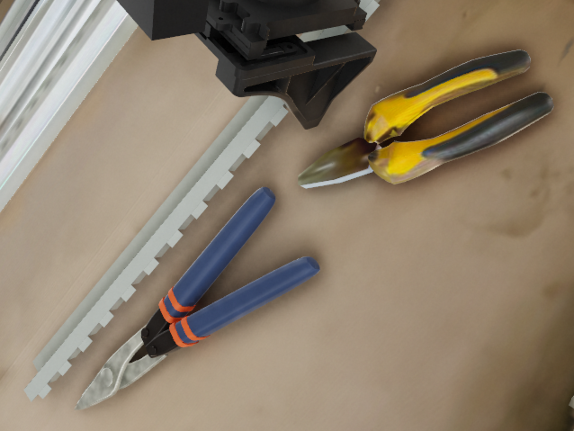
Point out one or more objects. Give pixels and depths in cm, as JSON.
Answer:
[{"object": "long notched metal strip", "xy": [165, 232], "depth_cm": 40.3}]

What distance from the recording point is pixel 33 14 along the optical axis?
1.751 feet

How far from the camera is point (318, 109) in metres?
0.35

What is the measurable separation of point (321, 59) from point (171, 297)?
8.33 inches

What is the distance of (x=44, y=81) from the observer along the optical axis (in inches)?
20.29

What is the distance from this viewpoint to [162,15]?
0.20m

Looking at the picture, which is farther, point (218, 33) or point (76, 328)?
point (76, 328)

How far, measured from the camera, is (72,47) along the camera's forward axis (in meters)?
0.50

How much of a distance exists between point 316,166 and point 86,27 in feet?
0.97

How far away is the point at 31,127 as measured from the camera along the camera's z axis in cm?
52.3

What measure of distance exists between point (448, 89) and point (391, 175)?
6.2 cm

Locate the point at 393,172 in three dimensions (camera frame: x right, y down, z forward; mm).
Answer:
(66, -27, 323)

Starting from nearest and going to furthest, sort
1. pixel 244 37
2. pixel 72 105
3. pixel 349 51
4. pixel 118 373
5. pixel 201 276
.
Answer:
pixel 244 37 < pixel 349 51 < pixel 201 276 < pixel 118 373 < pixel 72 105

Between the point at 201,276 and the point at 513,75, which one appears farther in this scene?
the point at 201,276

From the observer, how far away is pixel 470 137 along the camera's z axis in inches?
12.09

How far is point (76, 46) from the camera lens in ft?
1.64

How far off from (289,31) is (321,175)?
111 millimetres

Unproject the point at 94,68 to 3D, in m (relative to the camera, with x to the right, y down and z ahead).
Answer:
(-0.190, -0.145, 0.507)
